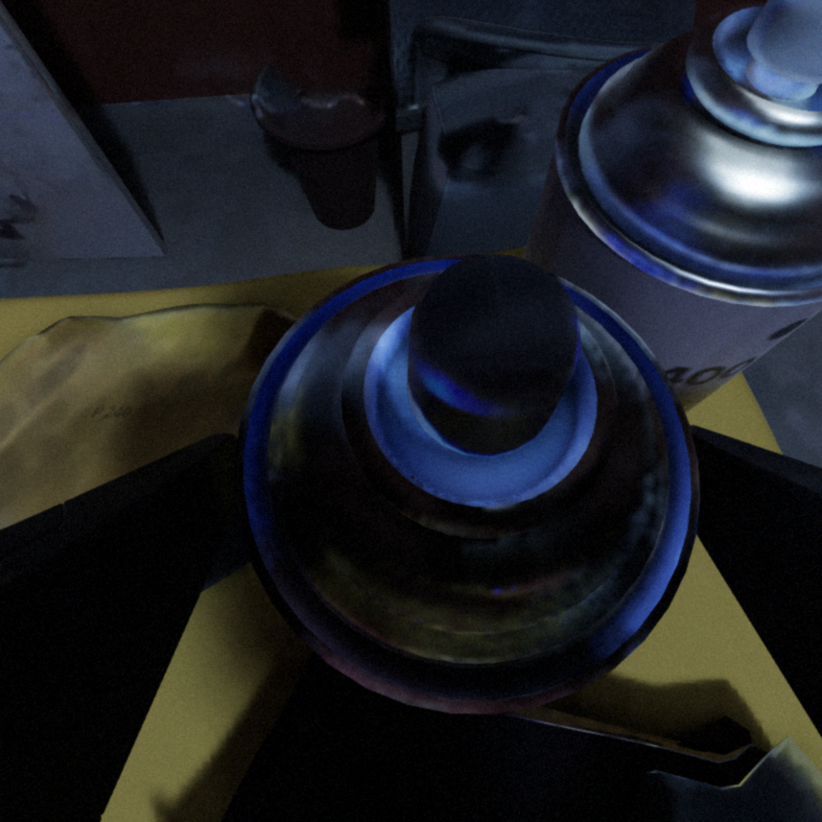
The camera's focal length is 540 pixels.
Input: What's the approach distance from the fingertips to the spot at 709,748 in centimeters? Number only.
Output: 3.9
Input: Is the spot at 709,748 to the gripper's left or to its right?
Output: right
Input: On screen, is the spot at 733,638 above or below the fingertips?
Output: Below
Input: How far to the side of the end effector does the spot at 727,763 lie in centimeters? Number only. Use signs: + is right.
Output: +9.4
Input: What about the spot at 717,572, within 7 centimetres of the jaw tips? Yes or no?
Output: No
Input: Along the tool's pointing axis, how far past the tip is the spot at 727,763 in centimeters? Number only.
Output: 2.6
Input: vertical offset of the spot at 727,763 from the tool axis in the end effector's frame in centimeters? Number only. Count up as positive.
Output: -12.9
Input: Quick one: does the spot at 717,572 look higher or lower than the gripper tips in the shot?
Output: Lower
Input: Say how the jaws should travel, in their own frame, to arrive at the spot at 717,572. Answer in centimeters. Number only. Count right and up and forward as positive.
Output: (+11.5, -10.0, +8.0)
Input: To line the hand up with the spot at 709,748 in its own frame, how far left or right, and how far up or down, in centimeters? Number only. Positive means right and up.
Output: (+9.7, -14.1)
